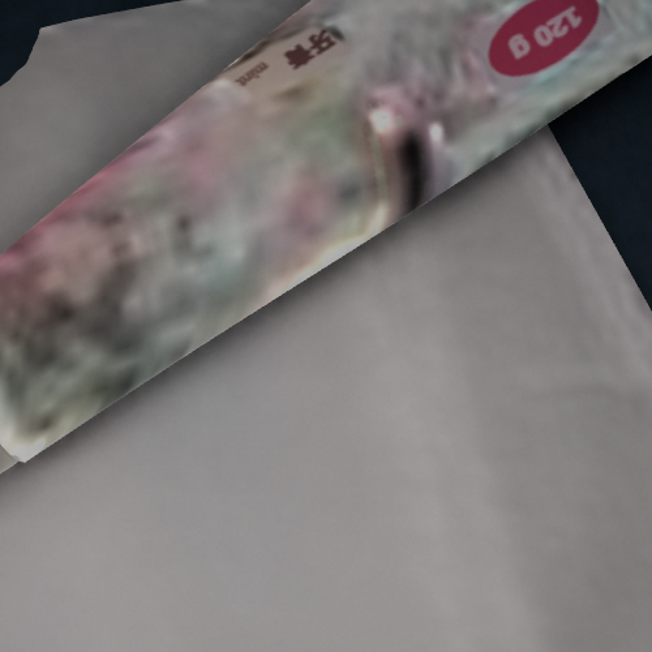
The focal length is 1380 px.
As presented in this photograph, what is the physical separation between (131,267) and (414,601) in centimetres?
7.9

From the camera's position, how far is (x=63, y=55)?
0.894ft

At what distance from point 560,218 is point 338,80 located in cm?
5.2

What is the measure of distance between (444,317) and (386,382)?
0.055 feet

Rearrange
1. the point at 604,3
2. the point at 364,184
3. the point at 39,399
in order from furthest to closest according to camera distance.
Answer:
1. the point at 604,3
2. the point at 364,184
3. the point at 39,399

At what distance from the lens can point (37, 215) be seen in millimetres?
263

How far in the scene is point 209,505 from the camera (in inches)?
9.93

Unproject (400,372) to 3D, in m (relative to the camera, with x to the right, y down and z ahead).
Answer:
(0.014, 0.009, 0.261)

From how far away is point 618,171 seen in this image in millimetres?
274

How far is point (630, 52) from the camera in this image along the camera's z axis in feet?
0.89

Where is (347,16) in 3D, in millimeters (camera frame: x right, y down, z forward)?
(4, -58, 262)

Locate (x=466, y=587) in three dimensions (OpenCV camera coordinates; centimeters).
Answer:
(2.6, 4.8, 25.2)

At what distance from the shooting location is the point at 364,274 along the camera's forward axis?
0.27 m

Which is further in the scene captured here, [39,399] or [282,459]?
[282,459]

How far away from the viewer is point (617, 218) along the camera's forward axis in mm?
272

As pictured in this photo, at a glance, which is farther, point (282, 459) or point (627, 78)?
point (627, 78)

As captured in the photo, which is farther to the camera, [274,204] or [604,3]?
[604,3]

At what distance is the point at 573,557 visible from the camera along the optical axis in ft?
0.83

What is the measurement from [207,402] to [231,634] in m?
0.04

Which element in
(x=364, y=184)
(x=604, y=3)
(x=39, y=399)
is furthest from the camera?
(x=604, y=3)

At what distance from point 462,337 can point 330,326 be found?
0.03 m

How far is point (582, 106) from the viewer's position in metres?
0.28

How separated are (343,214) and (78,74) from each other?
63mm
